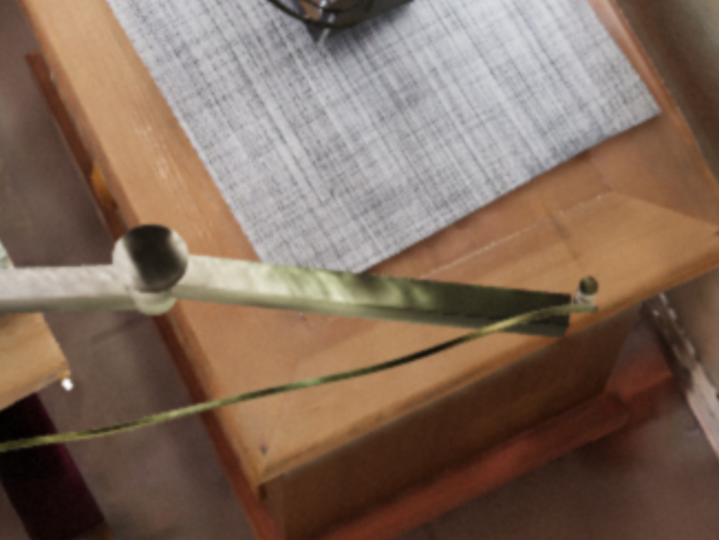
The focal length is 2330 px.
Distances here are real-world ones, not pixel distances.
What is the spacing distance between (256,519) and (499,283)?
57.3 cm

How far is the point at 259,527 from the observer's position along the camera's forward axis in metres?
2.25

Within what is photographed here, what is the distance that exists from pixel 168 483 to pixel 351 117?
67.6 cm

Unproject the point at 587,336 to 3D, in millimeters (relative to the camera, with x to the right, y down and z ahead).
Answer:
(199, 58, 2023)

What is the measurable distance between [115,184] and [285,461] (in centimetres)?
25.5

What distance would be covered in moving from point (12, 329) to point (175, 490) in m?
0.74

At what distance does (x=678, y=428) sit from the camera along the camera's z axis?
7.845 feet

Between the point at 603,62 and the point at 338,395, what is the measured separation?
34.0cm

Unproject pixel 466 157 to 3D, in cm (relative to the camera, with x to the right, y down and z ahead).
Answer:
(8.3, -8.7, 179.8)

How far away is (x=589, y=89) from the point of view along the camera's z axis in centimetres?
181.5

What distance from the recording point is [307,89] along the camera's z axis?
1813 mm

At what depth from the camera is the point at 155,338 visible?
2413 millimetres

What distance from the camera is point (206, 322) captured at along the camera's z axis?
1752mm

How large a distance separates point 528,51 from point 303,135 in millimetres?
190

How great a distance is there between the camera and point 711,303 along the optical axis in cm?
221.6

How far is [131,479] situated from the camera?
2365 millimetres

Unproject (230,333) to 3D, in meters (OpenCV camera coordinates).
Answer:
(-0.097, 0.048, 1.749)

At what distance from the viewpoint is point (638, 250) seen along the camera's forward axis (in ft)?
5.83
